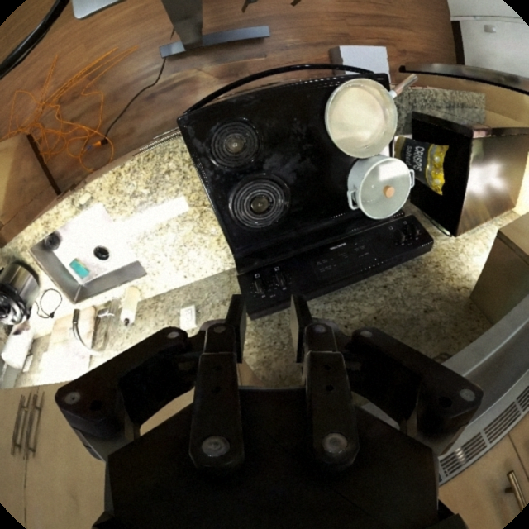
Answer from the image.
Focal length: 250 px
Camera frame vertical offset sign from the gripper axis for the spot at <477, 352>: down
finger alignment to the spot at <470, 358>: right: 224 mm and down: 85 mm
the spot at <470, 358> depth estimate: 188 mm
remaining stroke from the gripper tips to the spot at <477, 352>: 25 mm
